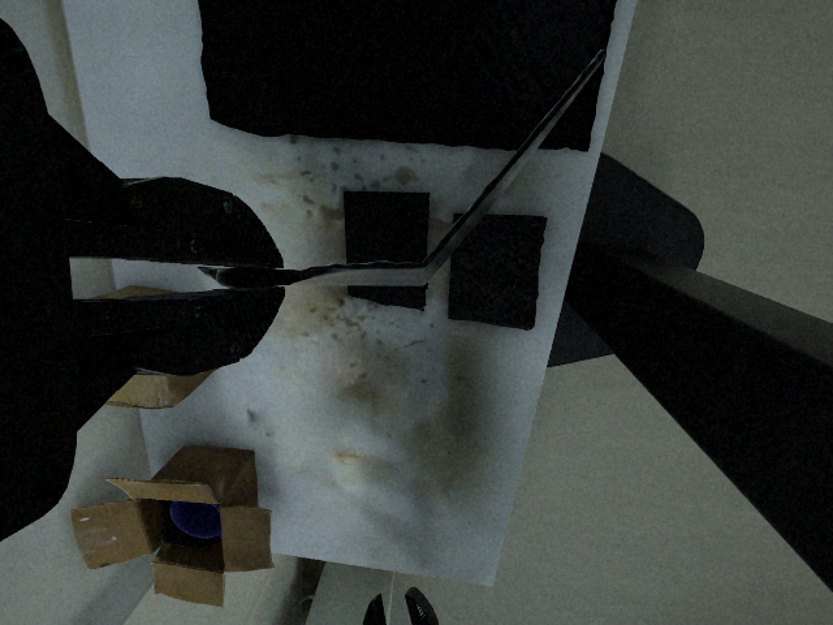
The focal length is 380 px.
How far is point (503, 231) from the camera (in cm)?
43.2
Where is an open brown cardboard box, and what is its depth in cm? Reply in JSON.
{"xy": [229, 485], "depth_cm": 53.4}
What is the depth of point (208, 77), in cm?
41.9
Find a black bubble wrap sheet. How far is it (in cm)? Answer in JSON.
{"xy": [509, 296], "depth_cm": 45.1}
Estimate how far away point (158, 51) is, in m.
0.418
